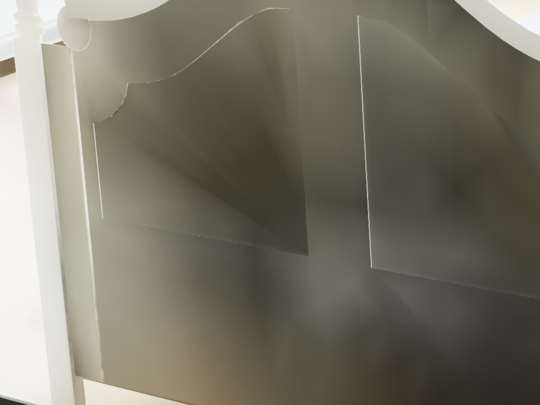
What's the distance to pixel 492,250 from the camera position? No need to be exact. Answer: Approximately 3.7m.
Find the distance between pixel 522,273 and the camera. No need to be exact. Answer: Approximately 3.7m.
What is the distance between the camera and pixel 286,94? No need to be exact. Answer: Approximately 3.8m.
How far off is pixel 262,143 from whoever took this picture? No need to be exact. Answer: Approximately 3.9m.
